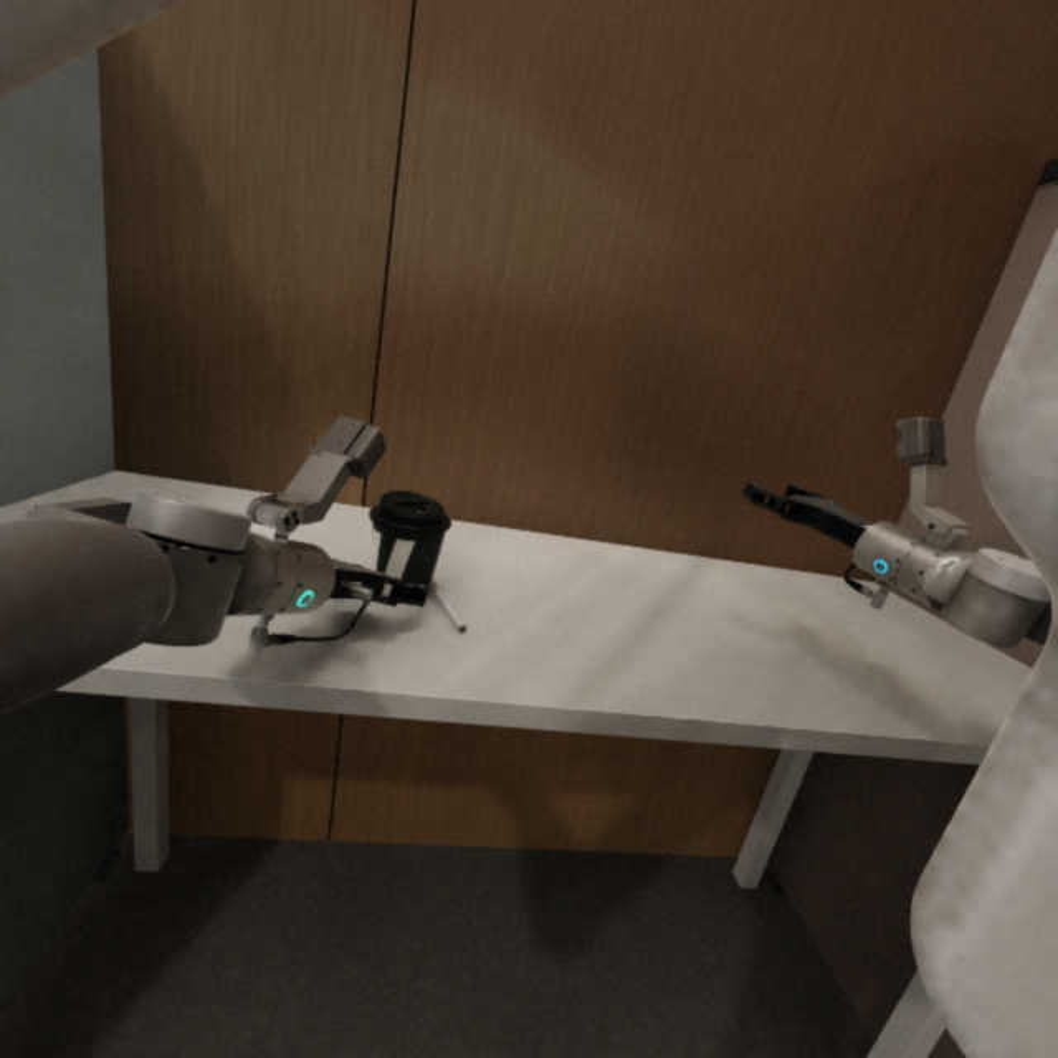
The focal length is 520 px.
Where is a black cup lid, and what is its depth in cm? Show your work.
Position in the image: (394, 506)
Opposite edges: (369, 512), (444, 512)
Size in pixels = 444 - 369 = 75 px
Real size ~ 8.0 cm
Depth = focal length * real size / size in pixels = 520 * 8.0 / 75 = 55.5 cm
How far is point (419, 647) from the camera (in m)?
0.494
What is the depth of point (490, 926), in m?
0.984
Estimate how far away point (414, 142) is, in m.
0.725
